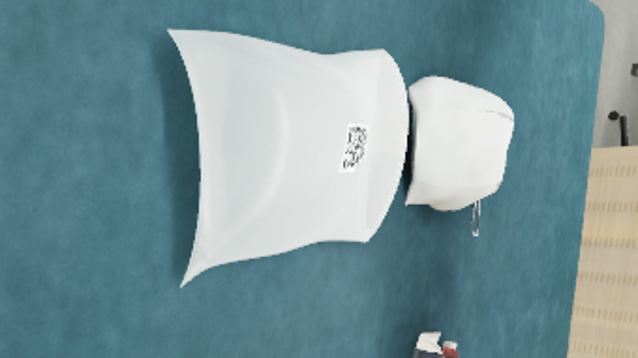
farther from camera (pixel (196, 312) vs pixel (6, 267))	pixel (196, 312)
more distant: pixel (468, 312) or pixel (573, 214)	pixel (573, 214)
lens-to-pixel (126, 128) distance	44.9 centimeters
